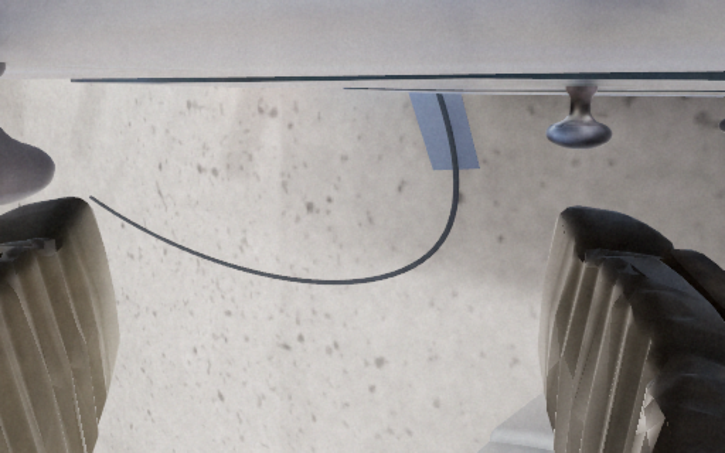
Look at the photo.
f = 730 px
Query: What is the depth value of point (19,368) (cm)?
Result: 7.7 cm
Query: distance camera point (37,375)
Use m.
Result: 0.080 m
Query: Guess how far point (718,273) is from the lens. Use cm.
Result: 8.3 cm
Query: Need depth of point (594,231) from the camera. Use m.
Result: 0.091 m
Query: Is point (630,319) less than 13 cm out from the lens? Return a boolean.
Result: true
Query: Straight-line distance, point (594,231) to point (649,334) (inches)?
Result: 1.1 in
